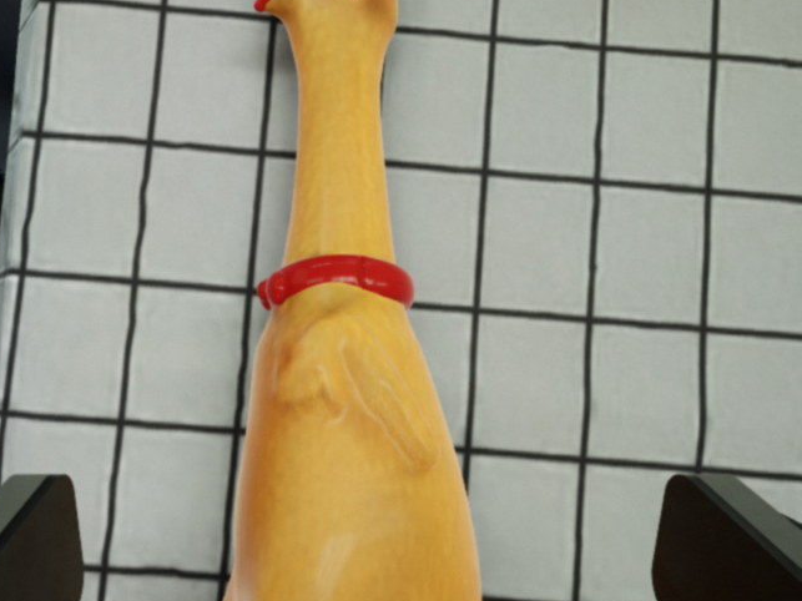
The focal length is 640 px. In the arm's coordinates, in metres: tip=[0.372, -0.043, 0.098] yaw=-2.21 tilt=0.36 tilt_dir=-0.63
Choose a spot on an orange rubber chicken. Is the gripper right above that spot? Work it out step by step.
Orange rubber chicken: at (327, 566)
Spot straight below the gripper: (353, 469)
Gap right in the image: about -0.006 m
Gap up in the image: about -0.019 m
Image right, in the arm's axes = (cos(yaw), sin(yaw)) = (cos(-2.21), sin(-2.21)) = (-0.597, -0.803)
Image up, in the arm's axes = (-sin(yaw), cos(yaw)) = (0.803, -0.597)
Move = gap right * image right + gap up * image up = -0.006 * (-0.597, -0.803) + (-0.019) * (0.803, -0.597) = (-0.012, 0.016) m
New position = tip + move = (0.372, -0.043) + (-0.012, 0.016) = (0.360, -0.027) m
Distance to move = sqrt((-0.012)^2 + 0.016^2) = 0.02000 m
Lined up (within 0.02 m)? 0.02000 >= 0.02, so no
